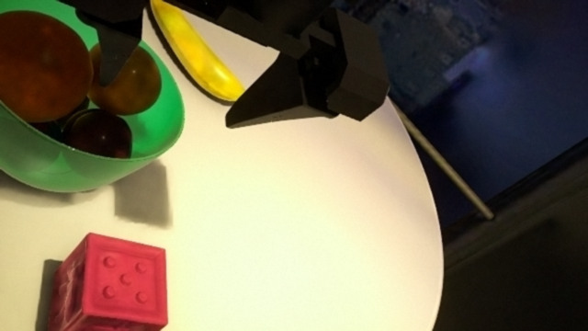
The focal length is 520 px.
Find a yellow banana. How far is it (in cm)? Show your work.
Position in the image: (178, 27)
Edges: (180, 61), (204, 41)
Apparent size = √((204 − 180)² + (61 − 41)²) = 31 px
Actual size ≈ 3.5 cm
Distance from the camera = focal length × actual size / apparent size = 520 × 3.5 / 31 = 58.7 cm
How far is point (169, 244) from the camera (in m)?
0.428
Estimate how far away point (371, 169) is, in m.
0.760
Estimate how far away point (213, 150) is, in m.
0.539
